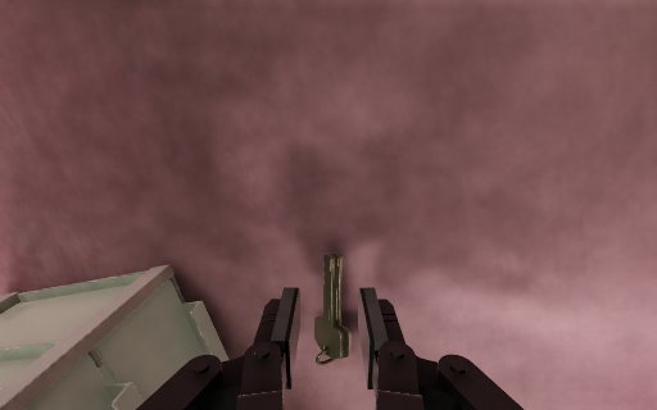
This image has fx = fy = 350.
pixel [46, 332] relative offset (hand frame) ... left: 14.2 centimeters / down: 2.2 centimeters / forward: 1.4 centimeters
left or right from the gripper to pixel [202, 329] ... left
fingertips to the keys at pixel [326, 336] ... left: 0.1 centimeters / down: 3.0 centimeters / forward: 2.2 centimeters
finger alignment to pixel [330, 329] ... right: 0.1 centimeters / down: 2.5 centimeters
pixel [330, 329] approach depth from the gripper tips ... 2.0 centimeters
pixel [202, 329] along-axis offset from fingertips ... 3.0 centimeters
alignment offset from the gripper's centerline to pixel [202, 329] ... left: 7.1 centimeters / down: 3.3 centimeters
